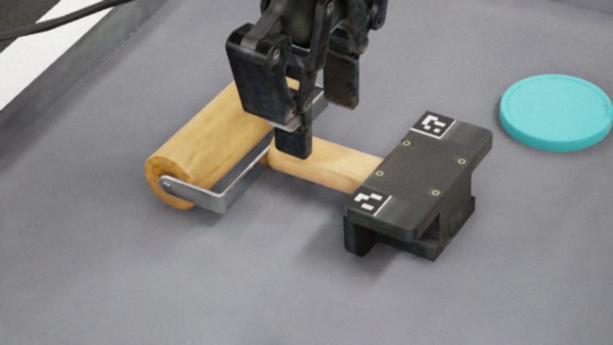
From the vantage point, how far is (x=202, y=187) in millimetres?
848

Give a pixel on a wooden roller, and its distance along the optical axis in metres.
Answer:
(419, 201), 0.794 metres

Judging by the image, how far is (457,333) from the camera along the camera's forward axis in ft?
2.540

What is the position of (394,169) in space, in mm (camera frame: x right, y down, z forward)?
(51, -2, 817)

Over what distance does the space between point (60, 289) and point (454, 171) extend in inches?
9.29

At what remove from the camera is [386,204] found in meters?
0.793

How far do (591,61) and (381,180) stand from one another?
0.231 metres

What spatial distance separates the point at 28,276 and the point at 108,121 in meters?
0.150

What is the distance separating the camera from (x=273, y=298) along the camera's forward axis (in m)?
0.800

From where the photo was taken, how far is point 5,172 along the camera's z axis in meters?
0.899

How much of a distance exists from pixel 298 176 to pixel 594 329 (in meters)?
0.203

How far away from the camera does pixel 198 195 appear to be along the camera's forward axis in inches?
33.07

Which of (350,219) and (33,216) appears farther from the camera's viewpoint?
(33,216)

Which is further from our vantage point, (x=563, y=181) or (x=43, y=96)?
(x=43, y=96)

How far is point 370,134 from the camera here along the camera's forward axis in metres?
0.913

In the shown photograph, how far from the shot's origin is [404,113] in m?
0.929

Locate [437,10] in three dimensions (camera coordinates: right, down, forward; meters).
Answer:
(0.095, -0.116, 1.022)
